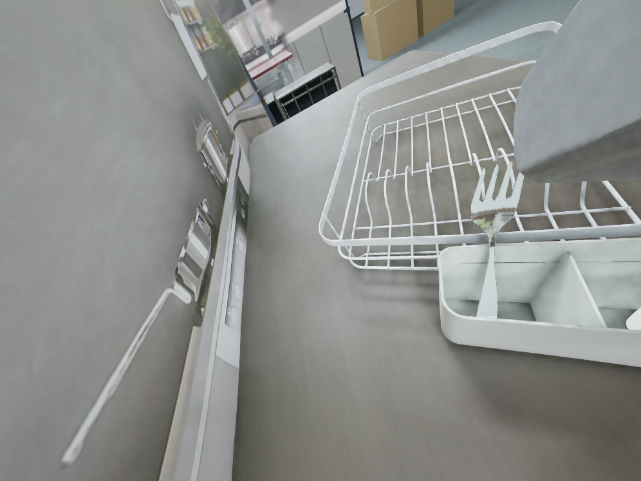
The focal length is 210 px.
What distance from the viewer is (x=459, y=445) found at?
0.169 metres

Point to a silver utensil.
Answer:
(492,219)

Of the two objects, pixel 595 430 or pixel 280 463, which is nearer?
pixel 595 430

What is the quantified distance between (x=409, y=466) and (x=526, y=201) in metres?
0.309

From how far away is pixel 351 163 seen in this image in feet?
1.547

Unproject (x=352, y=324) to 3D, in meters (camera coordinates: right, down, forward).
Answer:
(0.038, 0.100, 0.258)

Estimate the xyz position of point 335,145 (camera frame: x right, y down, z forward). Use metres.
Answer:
(0.039, -0.251, 0.554)

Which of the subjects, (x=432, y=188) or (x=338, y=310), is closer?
(x=338, y=310)

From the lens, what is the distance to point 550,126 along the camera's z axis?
61 millimetres

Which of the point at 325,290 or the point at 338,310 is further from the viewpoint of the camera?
the point at 325,290

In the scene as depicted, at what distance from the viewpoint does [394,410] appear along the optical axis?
197 millimetres

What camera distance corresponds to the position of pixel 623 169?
0.205 feet

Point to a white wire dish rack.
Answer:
[472, 51]

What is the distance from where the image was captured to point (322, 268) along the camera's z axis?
32.7 cm

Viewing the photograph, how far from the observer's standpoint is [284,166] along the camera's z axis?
0.597 metres

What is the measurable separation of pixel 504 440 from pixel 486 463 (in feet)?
0.068

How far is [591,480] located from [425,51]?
0.994 meters

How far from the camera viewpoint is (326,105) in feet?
2.526

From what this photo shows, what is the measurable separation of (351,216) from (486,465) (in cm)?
30.4
